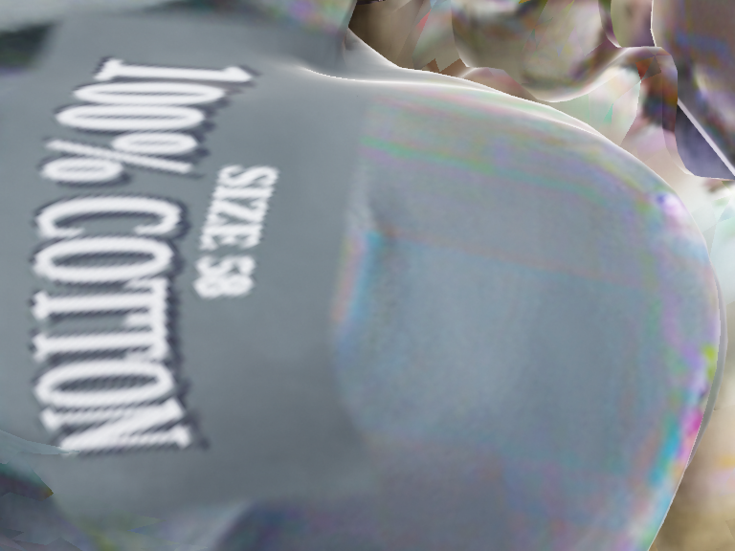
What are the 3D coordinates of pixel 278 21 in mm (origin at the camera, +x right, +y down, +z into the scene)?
(-22, -62, 213)

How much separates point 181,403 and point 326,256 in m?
0.04

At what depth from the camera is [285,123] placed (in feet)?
0.61

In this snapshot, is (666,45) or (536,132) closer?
(536,132)

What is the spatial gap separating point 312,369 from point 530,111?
9.3cm

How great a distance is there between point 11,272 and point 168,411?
0.04 m

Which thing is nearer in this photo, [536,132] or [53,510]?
[53,510]

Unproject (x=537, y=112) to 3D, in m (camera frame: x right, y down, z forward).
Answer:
(0.042, -0.040, 0.213)

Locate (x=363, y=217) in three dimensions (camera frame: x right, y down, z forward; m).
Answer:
(-0.001, -0.012, 0.178)

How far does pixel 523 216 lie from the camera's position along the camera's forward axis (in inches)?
7.31

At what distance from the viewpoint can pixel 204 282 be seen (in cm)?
15.6

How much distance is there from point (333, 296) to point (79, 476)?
5.5cm

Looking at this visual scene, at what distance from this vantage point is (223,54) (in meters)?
0.20

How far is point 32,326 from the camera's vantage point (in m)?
0.15

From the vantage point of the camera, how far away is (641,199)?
195mm

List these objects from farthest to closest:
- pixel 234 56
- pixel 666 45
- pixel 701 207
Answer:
pixel 666 45 → pixel 701 207 → pixel 234 56

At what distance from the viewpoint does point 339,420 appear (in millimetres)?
158

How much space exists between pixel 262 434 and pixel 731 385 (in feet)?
0.39

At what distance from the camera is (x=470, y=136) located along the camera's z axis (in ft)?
0.64

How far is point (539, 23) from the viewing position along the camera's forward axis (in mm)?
278

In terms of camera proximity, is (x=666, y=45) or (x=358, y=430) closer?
(x=358, y=430)

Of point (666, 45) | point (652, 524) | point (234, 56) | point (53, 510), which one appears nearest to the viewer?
point (53, 510)

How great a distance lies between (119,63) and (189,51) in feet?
0.06
